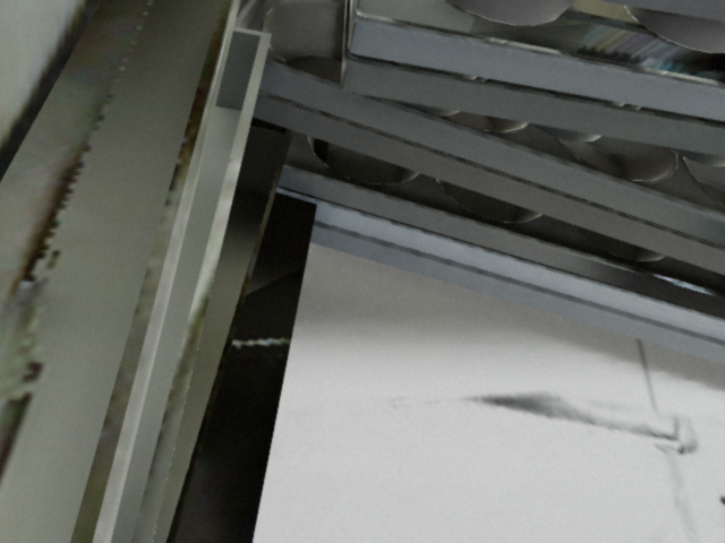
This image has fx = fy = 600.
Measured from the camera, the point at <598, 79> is 26.2 cm away.
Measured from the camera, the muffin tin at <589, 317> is 36.7 cm away.
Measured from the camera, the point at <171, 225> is 9.9 cm away.
